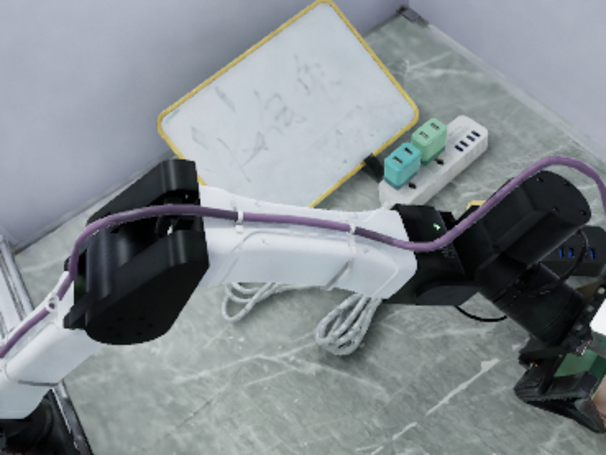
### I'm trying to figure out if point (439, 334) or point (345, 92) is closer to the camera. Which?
point (439, 334)

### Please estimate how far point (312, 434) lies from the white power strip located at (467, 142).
around 40.7 cm

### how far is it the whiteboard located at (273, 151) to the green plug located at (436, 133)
around 20.3 cm

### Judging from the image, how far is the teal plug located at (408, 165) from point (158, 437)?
around 42.8 cm

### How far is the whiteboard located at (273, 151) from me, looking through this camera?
around 78.4 cm

